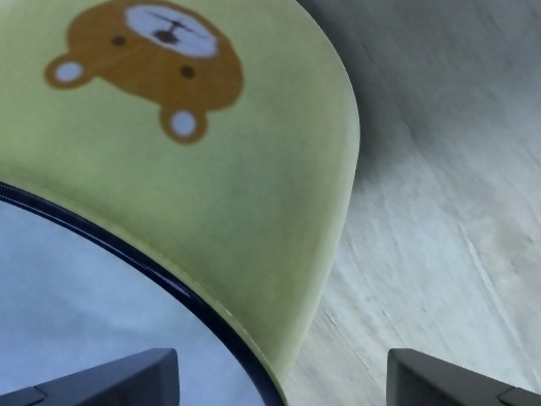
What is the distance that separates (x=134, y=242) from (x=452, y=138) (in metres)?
0.101

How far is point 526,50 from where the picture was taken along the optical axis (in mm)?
168

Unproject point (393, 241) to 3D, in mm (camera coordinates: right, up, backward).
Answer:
(32, -10, -213)

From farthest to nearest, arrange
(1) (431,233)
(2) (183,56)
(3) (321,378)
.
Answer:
(3) (321,378) > (1) (431,233) > (2) (183,56)

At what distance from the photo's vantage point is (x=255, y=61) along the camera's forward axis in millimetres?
147

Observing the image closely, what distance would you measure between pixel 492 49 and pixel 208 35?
0.062 meters

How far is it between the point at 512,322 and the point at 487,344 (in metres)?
0.012

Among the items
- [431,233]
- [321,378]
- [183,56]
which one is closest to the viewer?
[183,56]

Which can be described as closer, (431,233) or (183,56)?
(183,56)

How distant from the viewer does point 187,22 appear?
145mm

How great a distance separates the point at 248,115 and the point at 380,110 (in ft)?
0.184

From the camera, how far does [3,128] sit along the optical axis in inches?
4.78

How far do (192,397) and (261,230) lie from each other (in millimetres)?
62

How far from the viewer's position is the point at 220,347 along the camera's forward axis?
18.8 cm

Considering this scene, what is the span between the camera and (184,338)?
7.71 inches

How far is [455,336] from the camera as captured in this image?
0.231 m

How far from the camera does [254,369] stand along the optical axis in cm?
11.6

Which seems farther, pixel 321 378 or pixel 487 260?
pixel 321 378

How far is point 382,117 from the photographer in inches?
7.42

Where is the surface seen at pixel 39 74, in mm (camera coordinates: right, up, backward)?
(-35, 19, -130)

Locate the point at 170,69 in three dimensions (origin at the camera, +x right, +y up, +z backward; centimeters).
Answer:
(-1.6, 2.1, -13.6)
